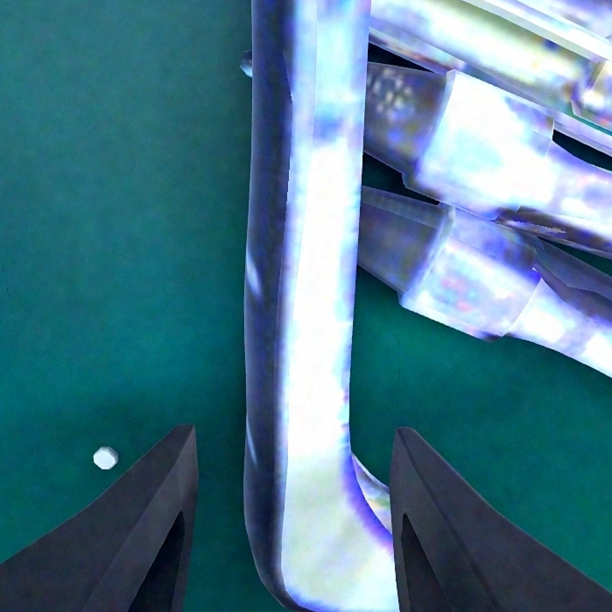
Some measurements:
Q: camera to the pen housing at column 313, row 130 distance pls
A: about 3.5 inches
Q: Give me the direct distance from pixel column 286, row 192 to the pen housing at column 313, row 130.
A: about 0.4 inches
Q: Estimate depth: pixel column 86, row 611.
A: about 2.4 inches
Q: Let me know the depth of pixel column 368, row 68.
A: about 4.3 inches
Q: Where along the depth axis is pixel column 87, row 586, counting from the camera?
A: about 2.5 inches
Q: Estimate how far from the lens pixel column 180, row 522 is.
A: about 4.1 inches
